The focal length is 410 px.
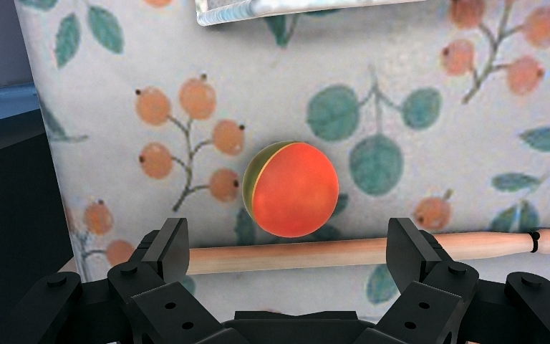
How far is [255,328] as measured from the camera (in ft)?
0.322

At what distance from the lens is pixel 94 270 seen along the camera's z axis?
272 mm

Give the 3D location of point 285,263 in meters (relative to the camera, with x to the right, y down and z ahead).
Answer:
(0.006, 0.054, 0.244)

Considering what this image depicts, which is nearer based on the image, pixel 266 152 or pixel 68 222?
pixel 266 152

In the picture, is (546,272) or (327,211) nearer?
(327,211)

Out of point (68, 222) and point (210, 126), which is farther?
point (68, 222)

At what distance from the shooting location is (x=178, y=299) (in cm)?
9.9

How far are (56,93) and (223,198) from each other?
0.113 meters

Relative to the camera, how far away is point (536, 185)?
23.5 centimetres

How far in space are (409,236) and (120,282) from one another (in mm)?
95

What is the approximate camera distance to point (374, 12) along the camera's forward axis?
0.212 metres

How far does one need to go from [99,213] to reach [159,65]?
0.102 metres

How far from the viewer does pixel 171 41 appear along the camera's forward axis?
223mm

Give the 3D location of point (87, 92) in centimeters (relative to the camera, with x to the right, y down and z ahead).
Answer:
(-10.7, -4.5, 23.4)

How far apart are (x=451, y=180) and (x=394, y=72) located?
0.071 metres

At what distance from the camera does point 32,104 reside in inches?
27.40

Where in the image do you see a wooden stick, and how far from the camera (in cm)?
[347,254], 24.0 cm

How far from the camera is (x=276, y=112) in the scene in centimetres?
23.1
